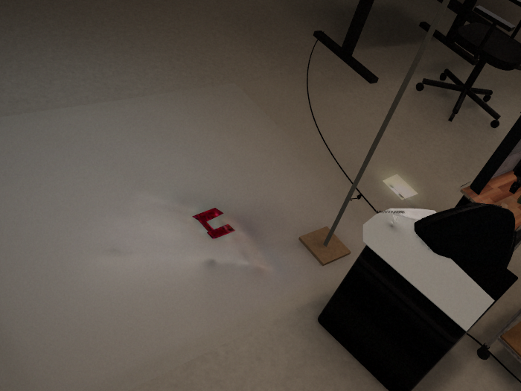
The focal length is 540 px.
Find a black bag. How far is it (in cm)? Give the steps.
Location: (458, 238)
Opposite edges: (413, 224), (516, 238)
Size in the image = √((516 - 413)² + (238 - 224)²) = 104 px
Actual size ≈ 36.1 cm
Depth = focal length · actual size / size in the image = 540 · 36.1 / 104 = 187.4 cm
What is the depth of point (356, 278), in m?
1.93
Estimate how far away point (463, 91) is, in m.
3.78
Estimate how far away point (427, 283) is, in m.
1.78
